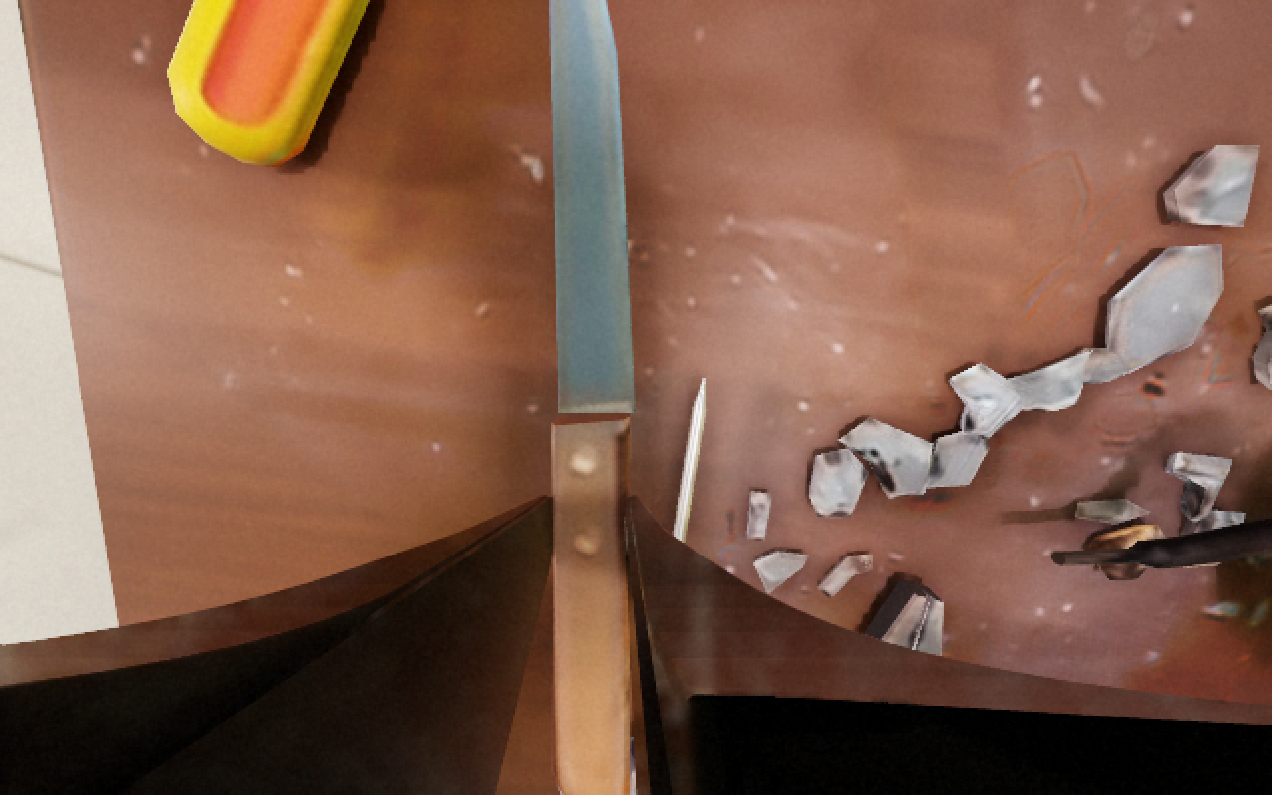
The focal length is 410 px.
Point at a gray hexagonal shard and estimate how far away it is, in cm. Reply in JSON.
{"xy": [1177, 305], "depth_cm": 13.2}
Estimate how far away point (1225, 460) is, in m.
0.144
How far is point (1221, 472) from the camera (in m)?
0.143
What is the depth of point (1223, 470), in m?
0.143
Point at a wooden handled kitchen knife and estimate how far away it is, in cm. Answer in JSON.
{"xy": [577, 114], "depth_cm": 9.4}
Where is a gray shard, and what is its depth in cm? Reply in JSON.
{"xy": [839, 577], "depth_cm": 15.6}
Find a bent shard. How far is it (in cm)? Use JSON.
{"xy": [1213, 470], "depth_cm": 14.3}
